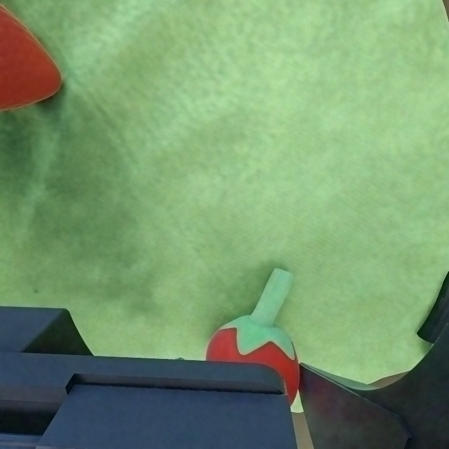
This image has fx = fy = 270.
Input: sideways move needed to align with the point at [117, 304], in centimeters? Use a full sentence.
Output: The left/right displacement of the point at [117, 304] relative to the tool tip is 7.8 cm to the left.
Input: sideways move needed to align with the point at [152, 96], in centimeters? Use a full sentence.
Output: The left/right displacement of the point at [152, 96] relative to the tool tip is 4.4 cm to the left.
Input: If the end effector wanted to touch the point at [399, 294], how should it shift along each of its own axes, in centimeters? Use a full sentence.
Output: The TCP reaches the point at [399, 294] after a tool-frame translation of 9.0 cm to the right, 3.4 cm up and 2.4 cm forward.
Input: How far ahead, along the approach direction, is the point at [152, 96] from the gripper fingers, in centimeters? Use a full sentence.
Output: Looking down the gripper's axis, the fingertips are behind the point at [152, 96] by 2.7 cm.
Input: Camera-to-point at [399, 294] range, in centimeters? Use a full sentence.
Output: The camera sees the point at [399, 294] at a depth of 15.2 cm.
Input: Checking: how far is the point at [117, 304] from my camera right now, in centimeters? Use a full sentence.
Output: Measured from the camera, the point at [117, 304] is 16.7 cm away.
